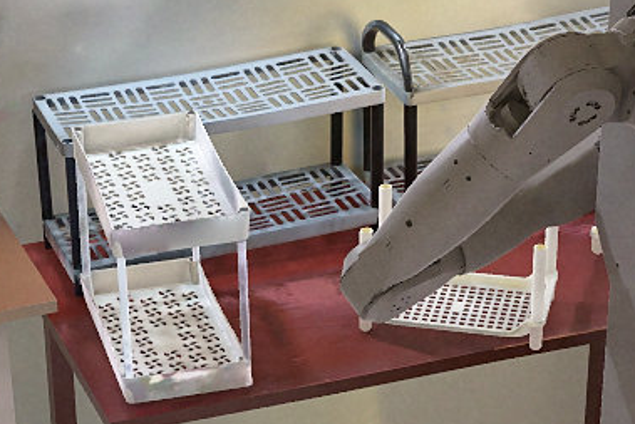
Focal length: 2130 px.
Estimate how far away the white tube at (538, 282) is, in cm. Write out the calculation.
True size ≈ 12.7 cm
Opposite edges: (536, 321), (540, 244)
Apparent size = √((540 - 536)² + (321 - 244)²) = 77 px
Depth = focal length × true size / apparent size = 2130 × 12.7 / 77 = 351.3 cm
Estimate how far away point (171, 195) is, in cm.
336.2
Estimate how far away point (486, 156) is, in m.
2.926
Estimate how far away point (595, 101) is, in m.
2.857
